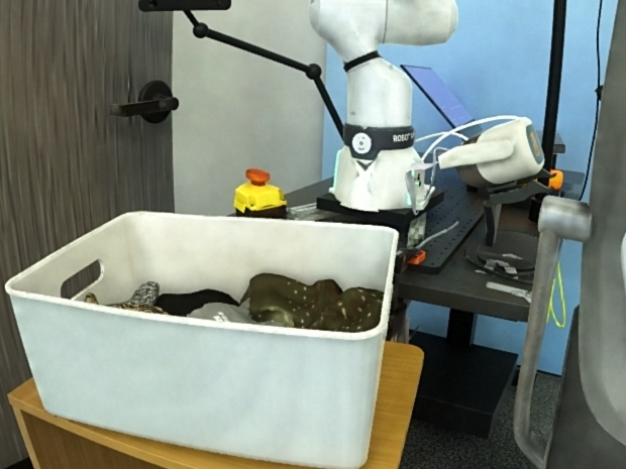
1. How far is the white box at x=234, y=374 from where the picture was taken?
45.0 centimeters
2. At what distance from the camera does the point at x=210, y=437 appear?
48.6 centimeters
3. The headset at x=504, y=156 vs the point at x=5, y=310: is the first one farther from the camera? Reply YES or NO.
NO
